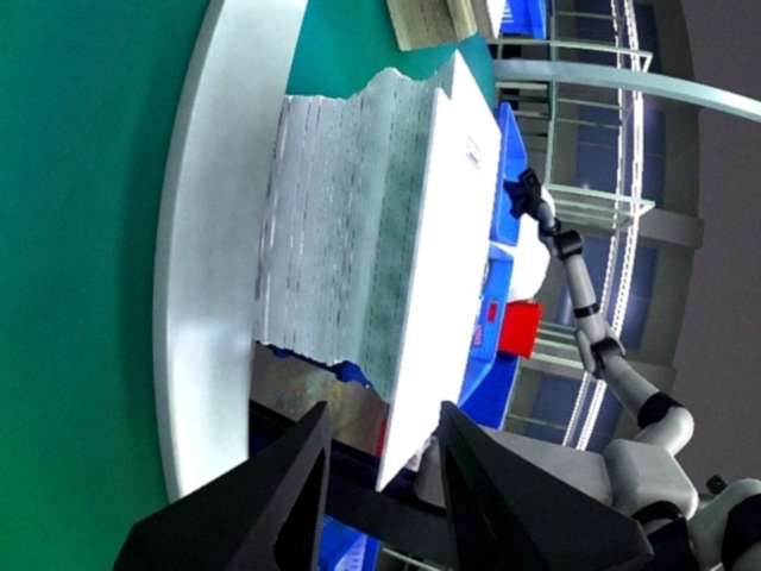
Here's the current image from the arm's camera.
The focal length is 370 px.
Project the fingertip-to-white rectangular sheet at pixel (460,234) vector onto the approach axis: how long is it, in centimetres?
The remaining forward travel before the fingers are even with the white rectangular sheet at pixel (460,234) is 6.7 centimeters.

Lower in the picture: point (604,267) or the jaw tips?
The jaw tips are lower in the picture.

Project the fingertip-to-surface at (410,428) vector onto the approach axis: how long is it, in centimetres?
The remaining forward travel before the fingers are even with the surface at (410,428) is 2.6 centimeters.

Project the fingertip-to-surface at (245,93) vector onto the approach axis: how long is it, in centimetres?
The remaining forward travel before the fingers are even with the surface at (245,93) is 9.5 centimeters.

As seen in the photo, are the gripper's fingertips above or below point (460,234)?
The gripper's fingertips appear below point (460,234) in the photo.

